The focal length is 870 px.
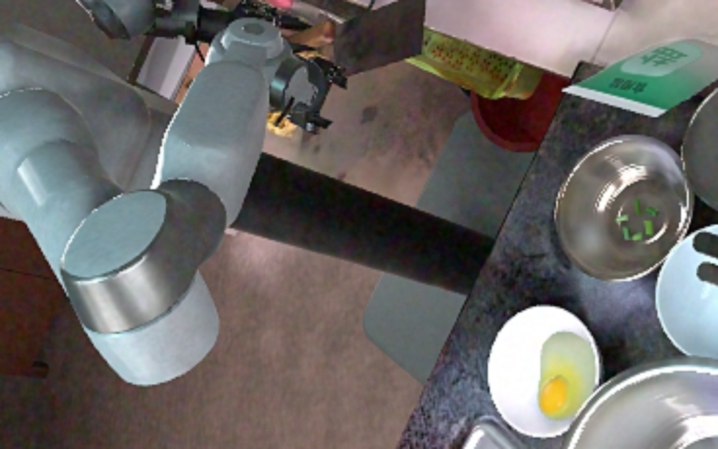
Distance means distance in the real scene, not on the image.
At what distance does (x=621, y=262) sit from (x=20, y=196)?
2.124ft

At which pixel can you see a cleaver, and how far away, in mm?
(365,49), 1254 mm

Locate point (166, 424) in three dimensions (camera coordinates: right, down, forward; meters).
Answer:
(-0.648, 0.673, 2.924)

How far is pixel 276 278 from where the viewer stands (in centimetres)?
269.1

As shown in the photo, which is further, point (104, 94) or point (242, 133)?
point (104, 94)

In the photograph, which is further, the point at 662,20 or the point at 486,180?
the point at 486,180

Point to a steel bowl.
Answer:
(601,250)

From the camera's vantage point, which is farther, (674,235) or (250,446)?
(250,446)

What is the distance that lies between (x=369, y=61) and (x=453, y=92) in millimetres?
1123

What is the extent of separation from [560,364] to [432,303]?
0.855 m

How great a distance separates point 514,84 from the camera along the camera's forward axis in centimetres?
142.6

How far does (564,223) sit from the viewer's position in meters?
1.017

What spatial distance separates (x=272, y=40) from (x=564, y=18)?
0.476 m

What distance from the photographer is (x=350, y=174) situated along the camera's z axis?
8.385 feet

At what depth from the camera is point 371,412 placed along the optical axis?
227.5cm

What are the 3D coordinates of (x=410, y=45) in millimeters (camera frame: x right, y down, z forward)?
(71, -247, 1189)

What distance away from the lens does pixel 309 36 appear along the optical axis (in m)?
1.329

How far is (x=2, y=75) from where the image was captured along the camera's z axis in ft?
3.027

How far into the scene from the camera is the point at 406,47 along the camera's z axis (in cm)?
119.4
